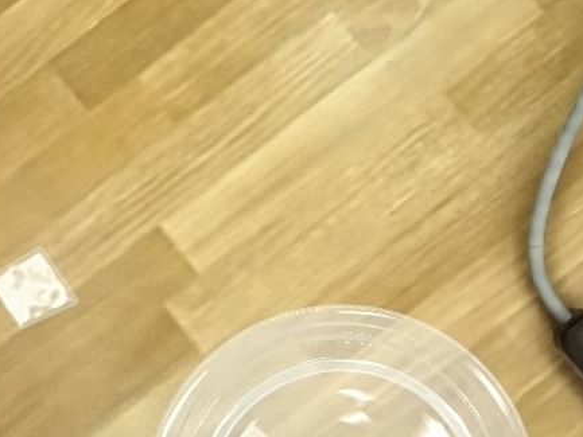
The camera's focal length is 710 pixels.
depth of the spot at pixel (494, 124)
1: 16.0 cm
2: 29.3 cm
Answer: 2: 29.3 cm
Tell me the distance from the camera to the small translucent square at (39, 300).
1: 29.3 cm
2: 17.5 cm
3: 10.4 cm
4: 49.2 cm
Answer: 1: 29.3 cm
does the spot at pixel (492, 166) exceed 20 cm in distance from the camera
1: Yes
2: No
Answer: 1: Yes
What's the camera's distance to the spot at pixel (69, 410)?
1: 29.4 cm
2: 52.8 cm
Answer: 1: 29.4 cm
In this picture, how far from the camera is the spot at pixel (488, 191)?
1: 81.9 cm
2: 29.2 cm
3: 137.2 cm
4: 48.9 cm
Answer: 2: 29.2 cm
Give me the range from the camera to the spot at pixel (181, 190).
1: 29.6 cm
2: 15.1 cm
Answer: 1: 29.6 cm
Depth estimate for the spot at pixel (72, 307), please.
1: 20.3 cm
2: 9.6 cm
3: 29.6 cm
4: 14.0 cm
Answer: 3: 29.6 cm
